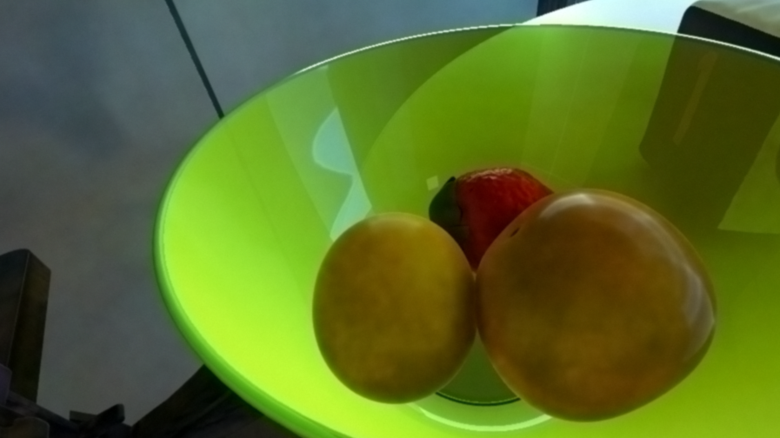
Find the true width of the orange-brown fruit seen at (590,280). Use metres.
0.054 m
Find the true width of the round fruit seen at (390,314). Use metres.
0.046 m
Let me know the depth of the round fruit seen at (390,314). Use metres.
0.094 m
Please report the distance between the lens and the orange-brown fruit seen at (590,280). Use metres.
0.083 m
